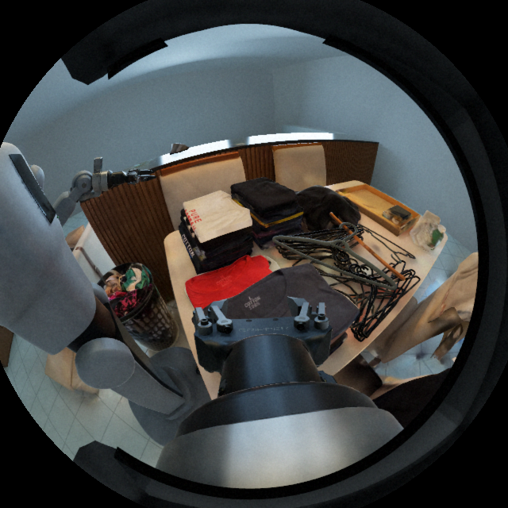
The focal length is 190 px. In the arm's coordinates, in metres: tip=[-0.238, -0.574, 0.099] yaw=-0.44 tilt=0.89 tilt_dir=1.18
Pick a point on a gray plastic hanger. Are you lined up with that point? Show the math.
Gray plastic hanger: at (350, 252)
Spot straight below the gripper: (260, 336)
Error right in the picture ≈ 0.295 m
Error up in the picture ≈ 0.257 m
Picture right, in the arm's axes = (cos(yaw), sin(yaw)) = (cos(-0.44), sin(-0.44)) = (0.905, -0.426)
Picture up, in the arm's axes = (-sin(yaw), cos(yaw)) = (0.426, 0.905)
Move = error right · picture right + error up · picture up = 0.295 · (0.905, -0.426) + 0.257 · (0.426, 0.905) = (0.376, 0.107) m
New position = tip + move = (-0.238, -0.574) + (0.376, 0.107) = (0.138, -0.467) m
Length of the move = √(0.376² + 0.107²) = 0.391 m
Lined up (within 0.02 m)? 0.391 ≥ 0.02, so no
